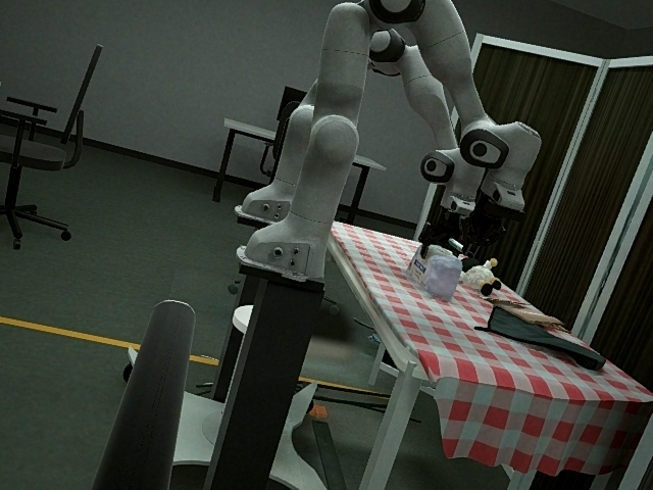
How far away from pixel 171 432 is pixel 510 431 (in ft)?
3.25

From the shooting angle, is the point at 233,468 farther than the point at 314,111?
Yes

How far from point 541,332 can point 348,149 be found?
71.5cm

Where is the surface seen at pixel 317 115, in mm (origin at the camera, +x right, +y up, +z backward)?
(-21, 306, -1408)

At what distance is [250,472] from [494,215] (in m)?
0.90

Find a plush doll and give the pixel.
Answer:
(480,274)

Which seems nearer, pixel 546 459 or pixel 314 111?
pixel 546 459

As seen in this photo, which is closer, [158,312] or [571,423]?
[158,312]

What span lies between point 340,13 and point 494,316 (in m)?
0.88

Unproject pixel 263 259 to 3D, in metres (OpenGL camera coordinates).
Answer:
(-0.148, -0.035, -1.403)

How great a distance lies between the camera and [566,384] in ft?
4.17

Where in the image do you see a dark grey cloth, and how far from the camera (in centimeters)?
(583,354), 141.0 centimeters

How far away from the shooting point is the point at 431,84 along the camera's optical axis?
1.70m

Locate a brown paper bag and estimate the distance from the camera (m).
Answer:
[531,314], 1.693 m

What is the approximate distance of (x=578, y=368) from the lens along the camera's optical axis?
4.611ft

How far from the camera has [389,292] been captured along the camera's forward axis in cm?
156.6

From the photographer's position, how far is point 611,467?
131.4 cm

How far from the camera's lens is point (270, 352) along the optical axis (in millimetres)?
1451

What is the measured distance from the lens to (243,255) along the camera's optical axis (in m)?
1.43

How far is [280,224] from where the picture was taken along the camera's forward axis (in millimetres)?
1430
